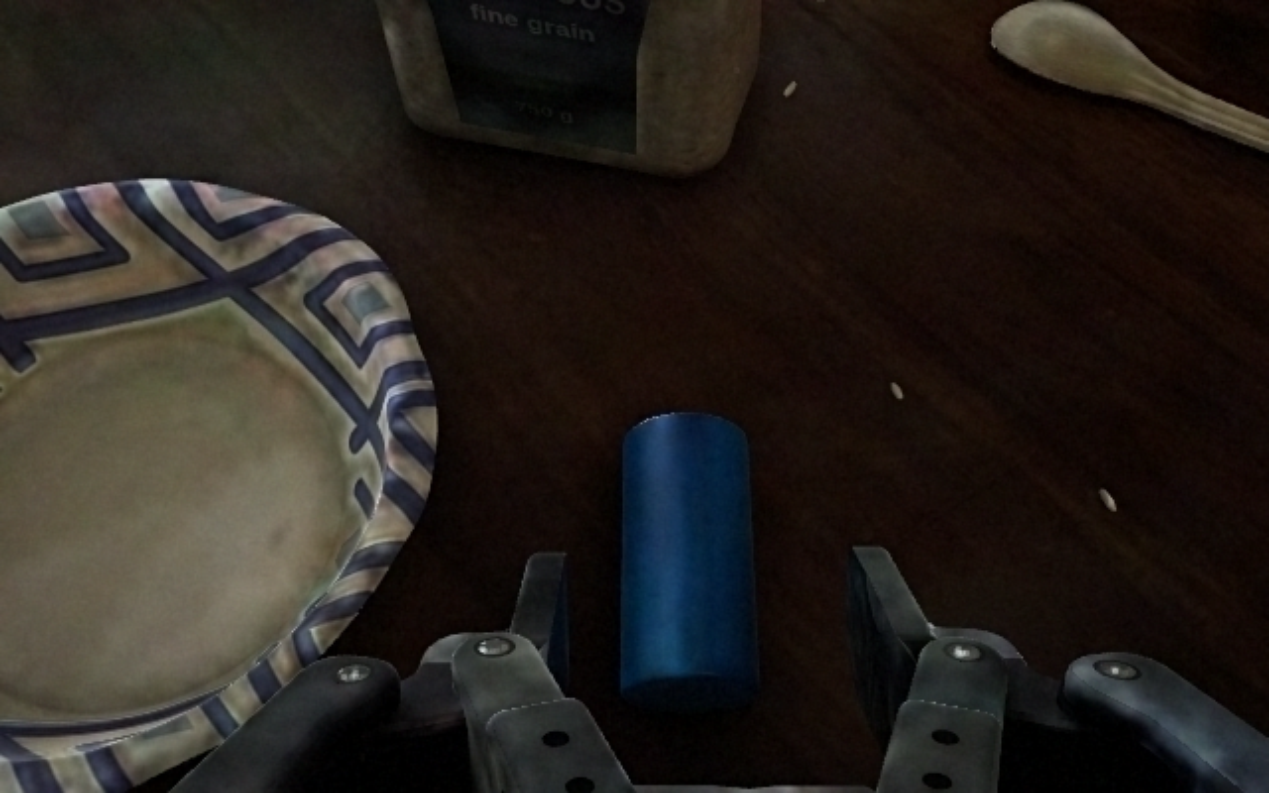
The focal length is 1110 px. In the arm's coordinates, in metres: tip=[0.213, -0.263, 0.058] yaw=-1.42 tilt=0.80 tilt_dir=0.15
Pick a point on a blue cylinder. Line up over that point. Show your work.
Blue cylinder: pixel (681, 619)
Spot straight below the gripper: (699, 633)
Offset right in the picture ≈ -0.004 m
Offset up in the picture ≈ 0.003 m
Picture right, in the arm's axes = (cos(yaw), sin(yaw)) = (cos(-1.42), sin(-1.42)) = (0.150, -0.989)
Picture up, in the arm's axes = (-sin(yaw), cos(yaw)) = (0.989, 0.150)
Move = offset right * picture right + offset up * picture up = -0.004 * (0.150, -0.989) + 0.003 * (0.989, 0.150) = (0.002, 0.004) m
Target = tip + move = (0.213, -0.263) + (0.002, 0.004) = (0.215, -0.259) m
Distance to move = sqrt(0.002^2 + 0.004^2) = 0.004 m
Lined up to begin with (within 0.02 m)? 0.004 < 0.02, so yes
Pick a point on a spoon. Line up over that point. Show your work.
Spoon: pixel (1075, 50)
Spot straight below the gripper: (699, 633)
Offset right in the picture ≈ 0.125 m
Offset up in the picture ≈ 0.195 m
Picture right, in the arm's axes = (cos(yaw), sin(yaw)) = (cos(-1.42), sin(-1.42)) = (0.150, -0.989)
Picture up, in the arm's axes = (-sin(yaw), cos(yaw)) = (0.989, 0.150)
Move = offset right * picture right + offset up * picture up = 0.125 * (0.150, -0.989) + 0.195 * (0.989, 0.150) = (0.212, -0.094) m
Target = tip + move = (0.213, -0.263) + (0.212, -0.094) = (0.425, -0.357) m
Distance to move = sqrt(0.212^2 + (-0.094)^2) = 0.232 m
Lined up to begin with (within 0.02 m)? 0.232 >= 0.02, so no
